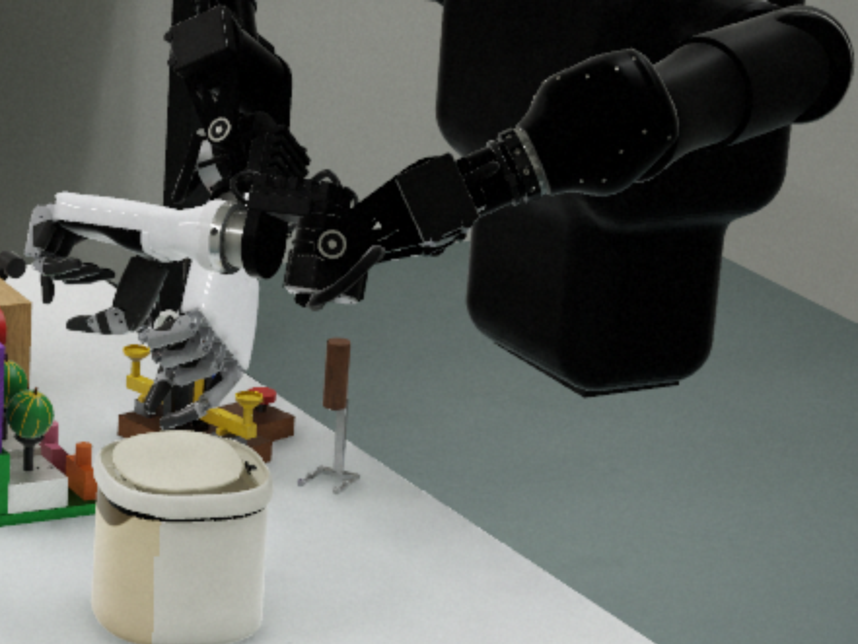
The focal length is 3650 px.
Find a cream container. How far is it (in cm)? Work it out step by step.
Position in the image: (203, 536)
Opposite edges: (95, 537), (266, 540)
Size in the image = √((266 − 95)² + (540 − 537)²) = 171 px
Physical size ≈ 13.2 cm
Depth = focal length × physical size ÷ size in the image = 3650 × 13.2 ÷ 171 = 281.8 cm
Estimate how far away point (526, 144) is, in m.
2.742
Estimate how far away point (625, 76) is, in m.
2.731
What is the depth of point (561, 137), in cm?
272.5
